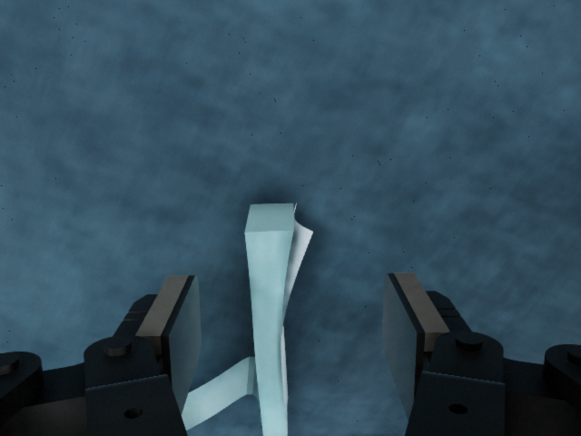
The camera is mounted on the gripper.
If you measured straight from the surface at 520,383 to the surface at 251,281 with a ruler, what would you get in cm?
Roughly 8.5 cm
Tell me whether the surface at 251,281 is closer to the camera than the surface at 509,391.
Nope
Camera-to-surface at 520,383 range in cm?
Roughly 11.0 cm
